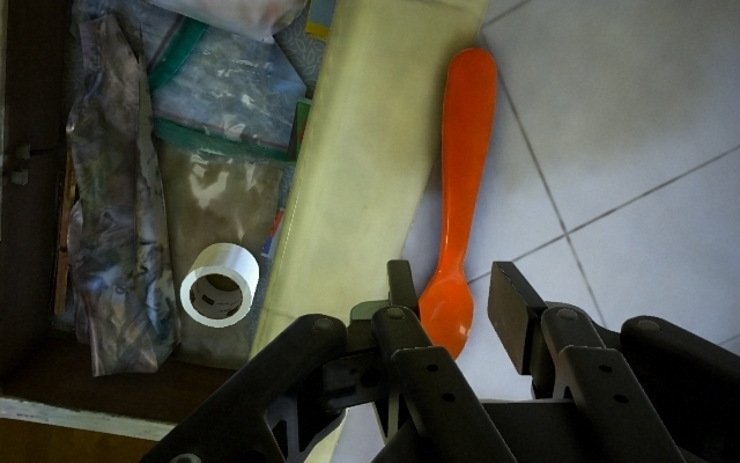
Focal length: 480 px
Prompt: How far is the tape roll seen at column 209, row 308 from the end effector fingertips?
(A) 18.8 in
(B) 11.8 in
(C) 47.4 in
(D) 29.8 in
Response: B

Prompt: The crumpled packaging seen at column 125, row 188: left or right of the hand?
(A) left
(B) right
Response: A

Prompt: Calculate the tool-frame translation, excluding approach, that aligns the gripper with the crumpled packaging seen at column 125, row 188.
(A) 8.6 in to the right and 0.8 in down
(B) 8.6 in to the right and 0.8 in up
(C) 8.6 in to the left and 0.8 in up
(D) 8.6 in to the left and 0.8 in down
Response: D

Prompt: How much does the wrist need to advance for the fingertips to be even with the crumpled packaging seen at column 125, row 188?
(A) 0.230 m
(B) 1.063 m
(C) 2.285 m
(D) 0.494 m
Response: A

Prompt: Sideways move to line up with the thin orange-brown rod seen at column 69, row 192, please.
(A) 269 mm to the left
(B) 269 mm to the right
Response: A

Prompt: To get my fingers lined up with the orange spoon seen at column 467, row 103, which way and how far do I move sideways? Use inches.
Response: 0.6 in to the right

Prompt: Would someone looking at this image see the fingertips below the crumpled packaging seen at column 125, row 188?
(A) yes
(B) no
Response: A

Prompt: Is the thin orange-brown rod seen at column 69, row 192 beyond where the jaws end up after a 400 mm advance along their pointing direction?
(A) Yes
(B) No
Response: B

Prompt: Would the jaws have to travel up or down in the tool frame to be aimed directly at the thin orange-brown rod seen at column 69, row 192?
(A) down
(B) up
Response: A

